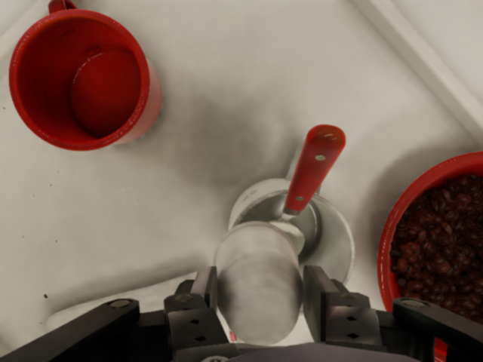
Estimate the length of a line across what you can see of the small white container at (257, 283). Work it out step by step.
True span ≈ 3.5 cm
Opposite edges: (217, 288), (301, 278)
Apparent span = √((301 − 217)² + (288 − 278)²) = 85 px
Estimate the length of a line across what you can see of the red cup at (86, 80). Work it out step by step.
True span ≈ 9.0 cm
Opposite edges: (41, 138), (127, 30)
Apparent span = √((127 − 41)² + (138 − 30)²) = 138 px
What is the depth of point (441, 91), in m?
0.34
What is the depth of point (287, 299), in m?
0.15
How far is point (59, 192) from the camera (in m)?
0.36
